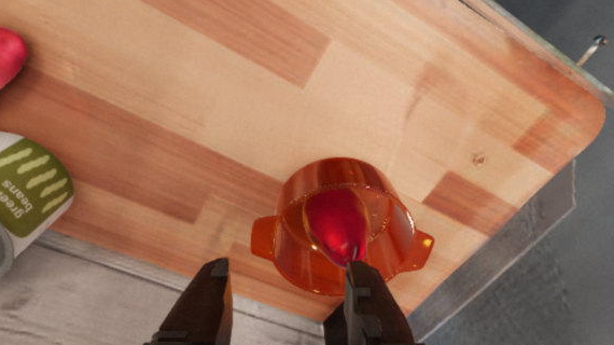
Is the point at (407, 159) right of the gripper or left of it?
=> right
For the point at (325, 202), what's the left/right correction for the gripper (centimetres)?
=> right 1.9 centimetres
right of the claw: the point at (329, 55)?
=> yes
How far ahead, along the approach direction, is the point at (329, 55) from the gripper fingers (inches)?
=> 2.9 inches
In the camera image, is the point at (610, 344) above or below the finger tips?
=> below
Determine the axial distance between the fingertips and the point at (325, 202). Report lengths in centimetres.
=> 6.0 centimetres
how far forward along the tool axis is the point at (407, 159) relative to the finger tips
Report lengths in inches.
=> 3.2 inches
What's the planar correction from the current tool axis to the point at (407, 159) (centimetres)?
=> right 7.0 centimetres, up 2.4 centimetres
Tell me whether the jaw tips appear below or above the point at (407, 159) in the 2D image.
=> below
